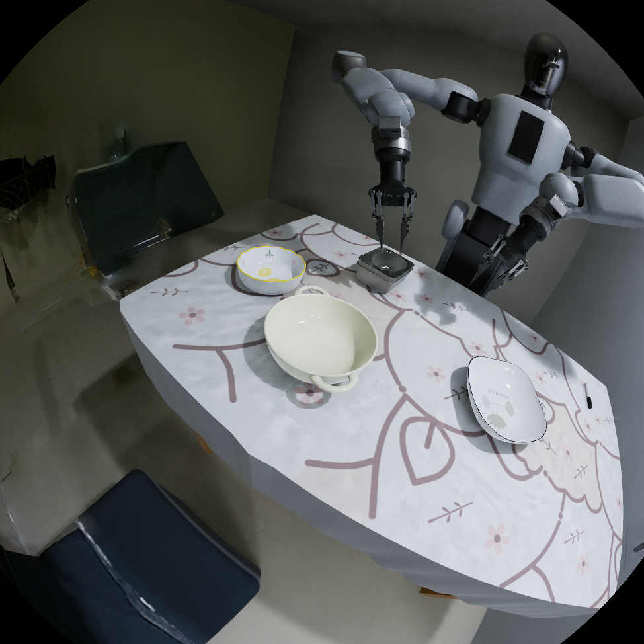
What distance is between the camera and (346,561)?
0.722 metres

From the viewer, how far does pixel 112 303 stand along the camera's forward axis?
1403 mm

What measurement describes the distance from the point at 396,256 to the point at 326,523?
597 millimetres

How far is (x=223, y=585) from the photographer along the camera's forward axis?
33.9cm

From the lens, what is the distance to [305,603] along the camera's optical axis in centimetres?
57.6

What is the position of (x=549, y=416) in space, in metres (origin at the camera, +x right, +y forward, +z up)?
(0.491, 0.423, -0.200)

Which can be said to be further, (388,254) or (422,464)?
(388,254)

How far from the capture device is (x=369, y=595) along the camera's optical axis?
62.1 cm

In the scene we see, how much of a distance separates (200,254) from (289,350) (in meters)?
1.866

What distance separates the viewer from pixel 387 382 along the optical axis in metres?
0.428

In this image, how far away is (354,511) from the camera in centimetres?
26.9

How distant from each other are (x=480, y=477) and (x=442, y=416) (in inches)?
4.64

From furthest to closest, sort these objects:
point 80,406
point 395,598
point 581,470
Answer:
point 80,406 → point 395,598 → point 581,470

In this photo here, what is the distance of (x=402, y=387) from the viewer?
0.426 m

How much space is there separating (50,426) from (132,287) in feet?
3.514

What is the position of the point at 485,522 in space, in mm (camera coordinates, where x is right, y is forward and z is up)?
(230, 263, -278)

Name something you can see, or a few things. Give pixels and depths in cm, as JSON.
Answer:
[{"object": "white bowl", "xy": [280, 278], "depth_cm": 57.8}, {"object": "steel rectangular dish", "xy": [366, 262], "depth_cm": 64.6}, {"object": "cream bowl", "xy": [319, 324], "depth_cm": 48.8}, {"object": "white square plate", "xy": [495, 385], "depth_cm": 45.8}]

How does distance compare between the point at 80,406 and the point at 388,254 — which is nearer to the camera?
the point at 388,254
